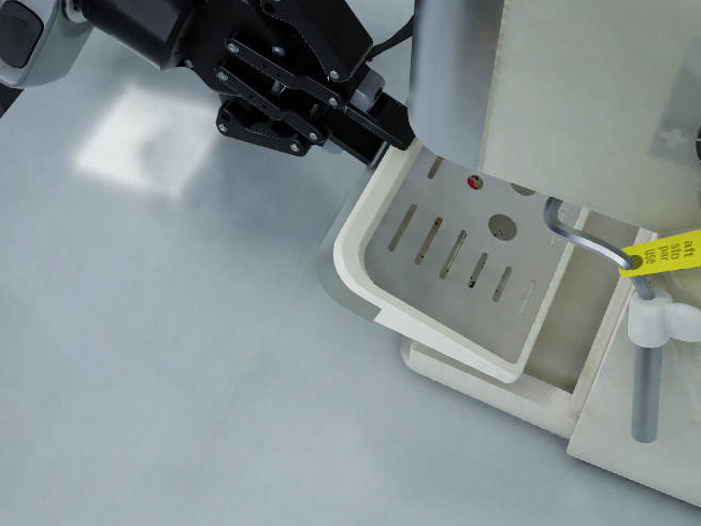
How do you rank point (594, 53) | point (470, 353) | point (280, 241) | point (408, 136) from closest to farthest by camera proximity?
point (594, 53) → point (470, 353) → point (408, 136) → point (280, 241)

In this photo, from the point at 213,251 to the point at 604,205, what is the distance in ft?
0.91

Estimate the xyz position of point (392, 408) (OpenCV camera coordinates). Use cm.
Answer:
(2.2, 7.5, 51.0)

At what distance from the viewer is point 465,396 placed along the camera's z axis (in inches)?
20.24

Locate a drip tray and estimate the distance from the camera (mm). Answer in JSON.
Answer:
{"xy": [347, 283], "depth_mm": 469}

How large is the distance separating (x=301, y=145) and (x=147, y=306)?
0.12 meters

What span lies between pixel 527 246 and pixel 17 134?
0.33m

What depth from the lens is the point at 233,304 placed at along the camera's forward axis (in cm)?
54.8

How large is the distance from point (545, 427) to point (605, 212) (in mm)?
179

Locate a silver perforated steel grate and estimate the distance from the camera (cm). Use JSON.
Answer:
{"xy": [388, 267], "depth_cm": 47.6}

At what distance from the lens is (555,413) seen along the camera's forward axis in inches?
19.05

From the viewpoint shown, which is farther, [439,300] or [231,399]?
[231,399]

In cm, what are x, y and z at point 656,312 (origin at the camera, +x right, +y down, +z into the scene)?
(10.7, 1.7, 34.7)

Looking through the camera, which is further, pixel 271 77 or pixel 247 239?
pixel 247 239

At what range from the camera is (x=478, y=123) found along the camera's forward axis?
0.34 m

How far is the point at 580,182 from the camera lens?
13.62 inches

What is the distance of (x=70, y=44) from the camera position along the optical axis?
1.755 ft

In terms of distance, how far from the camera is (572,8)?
292mm

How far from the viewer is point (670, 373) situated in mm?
405
